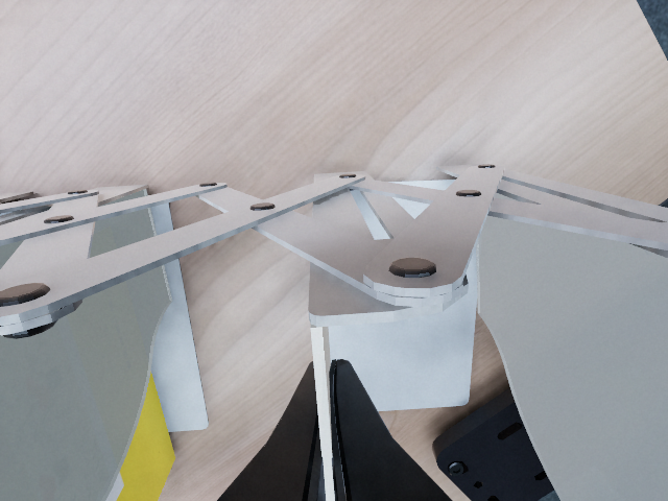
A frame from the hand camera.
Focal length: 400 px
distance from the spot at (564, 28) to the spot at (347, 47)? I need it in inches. 3.9 inches
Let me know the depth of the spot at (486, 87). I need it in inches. 7.5 inches
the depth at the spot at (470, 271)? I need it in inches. 8.4 inches
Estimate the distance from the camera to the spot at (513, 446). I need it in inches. 9.0 inches
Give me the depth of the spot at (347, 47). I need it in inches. 7.2 inches
